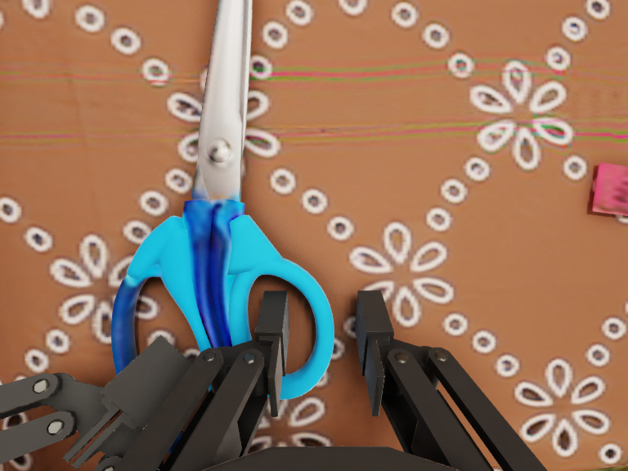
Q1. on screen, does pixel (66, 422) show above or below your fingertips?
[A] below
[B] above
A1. [A] below

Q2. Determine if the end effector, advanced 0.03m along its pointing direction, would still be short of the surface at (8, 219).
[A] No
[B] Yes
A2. [A] No

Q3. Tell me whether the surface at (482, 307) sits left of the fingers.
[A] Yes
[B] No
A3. [B] No

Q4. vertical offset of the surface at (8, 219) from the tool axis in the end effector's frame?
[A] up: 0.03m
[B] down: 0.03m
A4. [A] up: 0.03m

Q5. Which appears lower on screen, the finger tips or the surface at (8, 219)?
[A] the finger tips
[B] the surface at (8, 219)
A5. [A] the finger tips

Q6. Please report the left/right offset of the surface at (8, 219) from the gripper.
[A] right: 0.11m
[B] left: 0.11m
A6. [B] left: 0.11m

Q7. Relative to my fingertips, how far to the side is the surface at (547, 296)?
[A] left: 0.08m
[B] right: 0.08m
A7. [B] right: 0.08m

